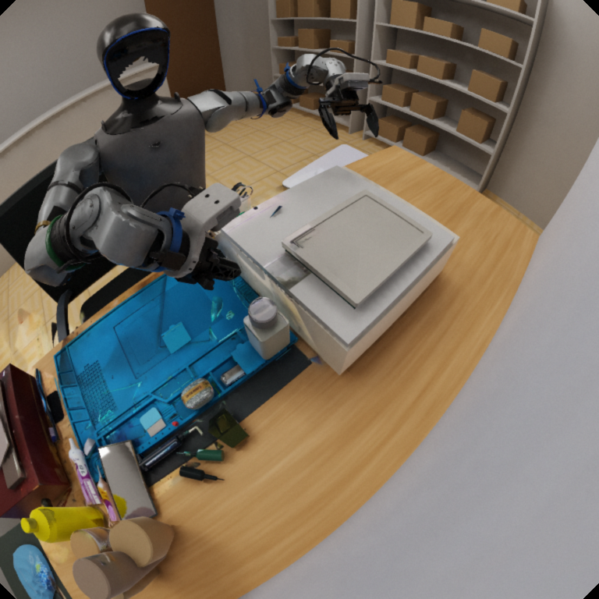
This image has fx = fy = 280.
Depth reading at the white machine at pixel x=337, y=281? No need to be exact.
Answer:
0.37 metres
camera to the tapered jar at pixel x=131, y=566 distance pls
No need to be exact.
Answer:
0.19 metres
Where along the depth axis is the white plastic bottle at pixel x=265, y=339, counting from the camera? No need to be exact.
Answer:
0.39 metres
